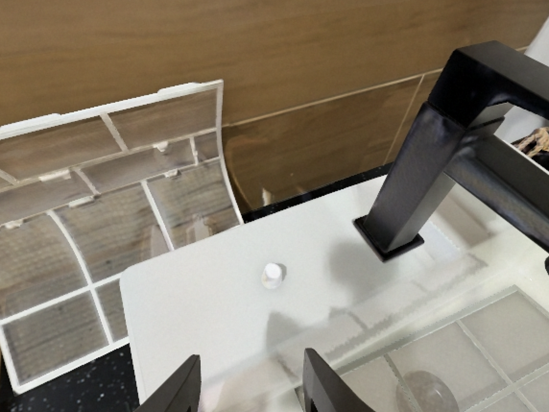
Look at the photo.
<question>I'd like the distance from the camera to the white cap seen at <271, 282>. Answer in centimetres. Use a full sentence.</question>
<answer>The range from the camera to the white cap seen at <271, 282> is 20.4cm.</answer>
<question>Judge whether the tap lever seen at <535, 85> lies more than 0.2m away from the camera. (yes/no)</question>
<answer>no</answer>
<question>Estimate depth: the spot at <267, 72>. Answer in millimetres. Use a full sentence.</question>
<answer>The camera sees the spot at <267, 72> at a depth of 283mm.</answer>
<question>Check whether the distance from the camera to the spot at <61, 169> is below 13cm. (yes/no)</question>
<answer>no</answer>
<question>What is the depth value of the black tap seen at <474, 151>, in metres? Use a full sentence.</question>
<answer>Looking through the camera, the black tap seen at <474, 151> is about 0.154m away.</answer>
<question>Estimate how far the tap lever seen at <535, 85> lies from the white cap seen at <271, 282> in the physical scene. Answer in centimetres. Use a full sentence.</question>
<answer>The distance of the white cap seen at <271, 282> from the tap lever seen at <535, 85> is about 17.1cm.</answer>
